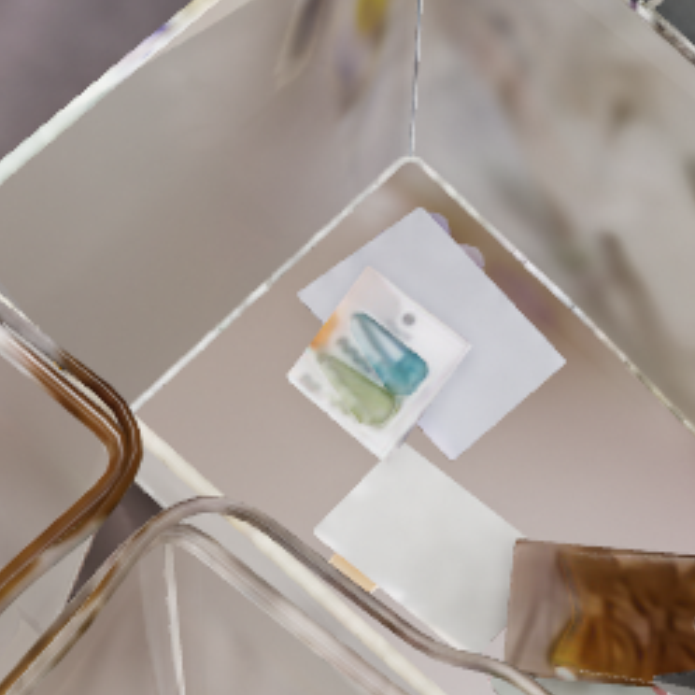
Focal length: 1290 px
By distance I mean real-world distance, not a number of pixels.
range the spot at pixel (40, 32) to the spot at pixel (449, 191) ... 21 centimetres
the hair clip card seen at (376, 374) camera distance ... 58 centimetres
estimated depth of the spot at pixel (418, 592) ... 54 centimetres
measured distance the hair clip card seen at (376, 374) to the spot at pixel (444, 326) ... 4 centimetres
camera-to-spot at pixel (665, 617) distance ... 54 centimetres
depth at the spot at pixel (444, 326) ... 59 centimetres
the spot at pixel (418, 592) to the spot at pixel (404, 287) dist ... 14 centimetres
